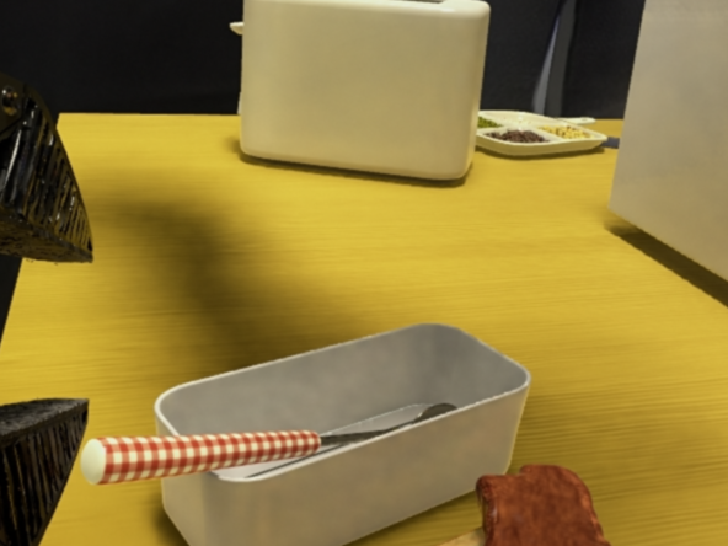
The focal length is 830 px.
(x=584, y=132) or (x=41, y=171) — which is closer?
(x=41, y=171)

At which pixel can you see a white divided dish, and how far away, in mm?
[547, 132], 974 mm

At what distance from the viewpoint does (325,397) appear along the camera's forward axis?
14.47 inches

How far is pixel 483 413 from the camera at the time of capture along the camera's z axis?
0.33m

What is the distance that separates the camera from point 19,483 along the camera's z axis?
0.15 m

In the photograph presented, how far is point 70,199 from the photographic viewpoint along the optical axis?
176 mm

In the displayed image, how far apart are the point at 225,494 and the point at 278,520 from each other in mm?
24

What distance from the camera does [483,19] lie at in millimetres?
762

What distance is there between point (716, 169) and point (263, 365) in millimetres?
370

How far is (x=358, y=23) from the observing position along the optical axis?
29.27 inches

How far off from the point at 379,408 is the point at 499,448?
66mm

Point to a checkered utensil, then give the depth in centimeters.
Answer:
(98,460), 24.1 centimeters

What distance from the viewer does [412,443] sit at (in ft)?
1.02

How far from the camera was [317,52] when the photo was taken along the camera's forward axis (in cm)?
76.0

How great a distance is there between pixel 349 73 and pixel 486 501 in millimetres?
538

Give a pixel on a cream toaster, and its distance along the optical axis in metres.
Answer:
(331, 49), 0.756 metres

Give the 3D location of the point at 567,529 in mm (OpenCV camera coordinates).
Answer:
(70, 88, 284)

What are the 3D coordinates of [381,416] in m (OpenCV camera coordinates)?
(0.008, 0.067, 0.391)

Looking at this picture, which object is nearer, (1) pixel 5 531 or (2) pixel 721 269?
(1) pixel 5 531

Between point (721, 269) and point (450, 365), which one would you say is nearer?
point (450, 365)
